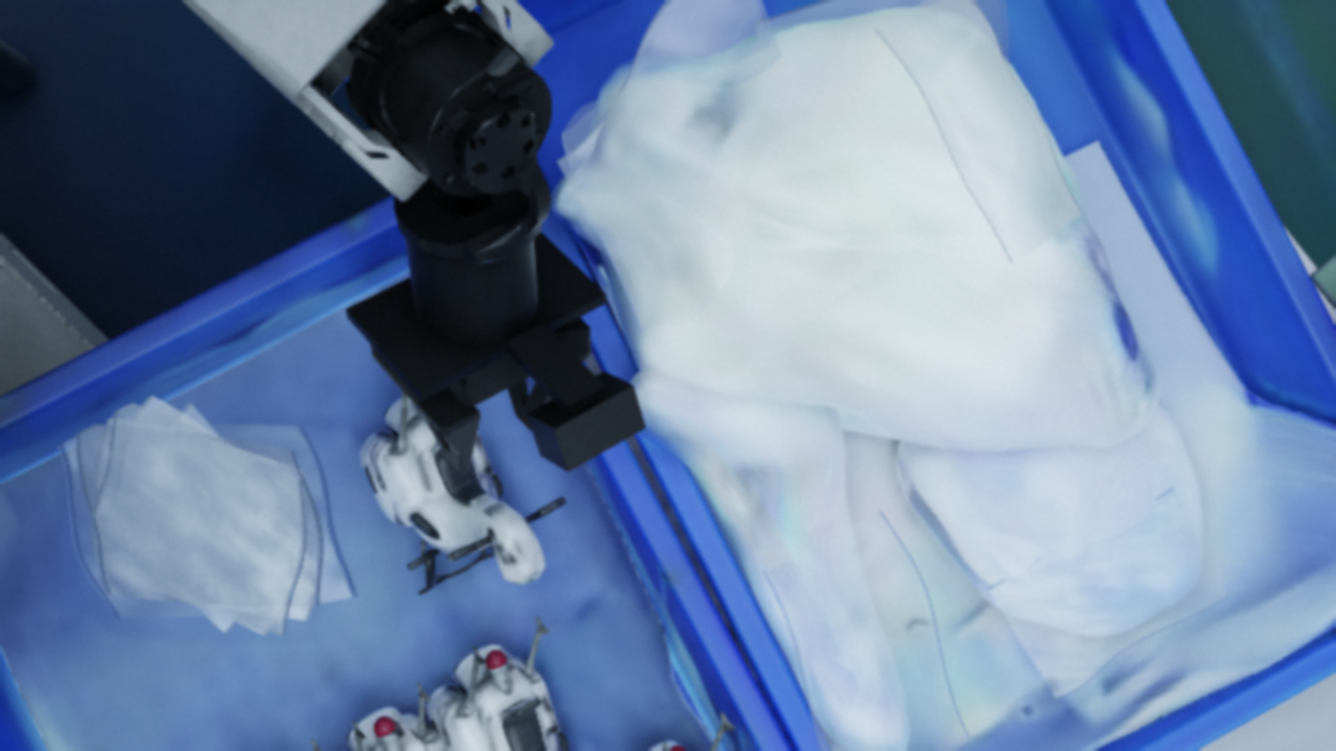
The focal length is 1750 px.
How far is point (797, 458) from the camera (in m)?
0.94
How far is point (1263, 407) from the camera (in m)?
1.04
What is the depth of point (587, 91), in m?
1.04
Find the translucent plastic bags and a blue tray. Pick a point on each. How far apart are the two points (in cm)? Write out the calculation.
Translucent plastic bags: at (211, 531), depth ≈ 97.2 cm
Blue tray: at (286, 294), depth ≈ 94.9 cm
Offset in the image plane ≈ 13.9 cm
Depth offset = 97.2 - 94.9 = 2.3 cm
Distance = √(offset in the image plane² + depth offset²) = √(13.9² + 2.3²) = 14.1 cm
